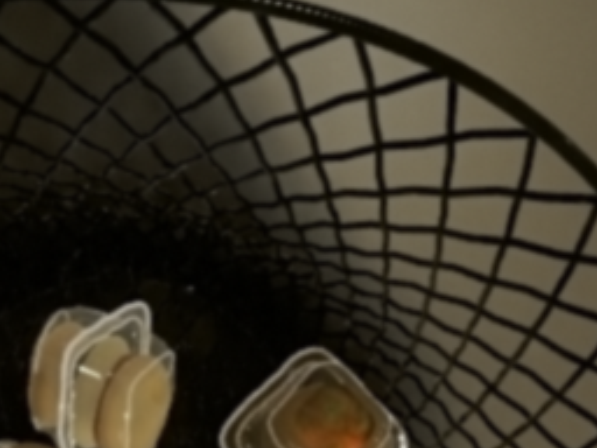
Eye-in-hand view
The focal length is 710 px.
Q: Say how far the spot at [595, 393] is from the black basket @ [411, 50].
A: 0.163 m
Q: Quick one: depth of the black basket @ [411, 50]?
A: 0.076 m
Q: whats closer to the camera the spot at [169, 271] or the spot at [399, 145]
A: The spot at [399, 145]
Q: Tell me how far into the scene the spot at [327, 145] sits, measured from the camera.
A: 0.186 m
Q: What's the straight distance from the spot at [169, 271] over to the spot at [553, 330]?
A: 0.111 m
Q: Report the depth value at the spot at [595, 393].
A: 0.202 m
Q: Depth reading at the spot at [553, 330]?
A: 0.199 m
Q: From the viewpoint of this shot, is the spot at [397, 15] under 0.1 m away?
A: No
